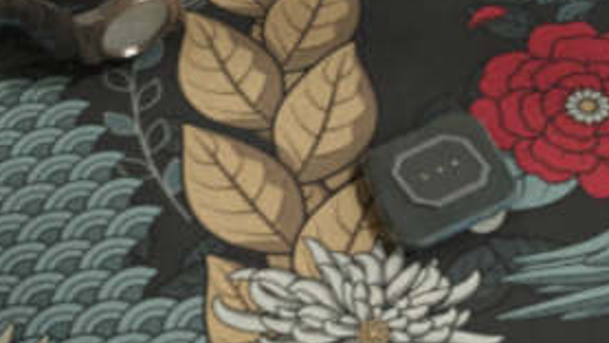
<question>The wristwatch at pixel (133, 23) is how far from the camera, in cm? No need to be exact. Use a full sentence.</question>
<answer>The distance from the camera to the wristwatch at pixel (133, 23) is 41cm.</answer>
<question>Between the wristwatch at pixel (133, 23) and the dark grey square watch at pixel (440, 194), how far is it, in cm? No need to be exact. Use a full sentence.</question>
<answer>The dark grey square watch at pixel (440, 194) and the wristwatch at pixel (133, 23) are 11cm apart.</answer>
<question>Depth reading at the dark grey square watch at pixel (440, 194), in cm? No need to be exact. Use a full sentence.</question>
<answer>The camera sees the dark grey square watch at pixel (440, 194) at a depth of 38cm.</answer>
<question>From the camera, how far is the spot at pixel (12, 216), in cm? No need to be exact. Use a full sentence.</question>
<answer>By my estimate, the spot at pixel (12, 216) is 39cm from the camera.</answer>
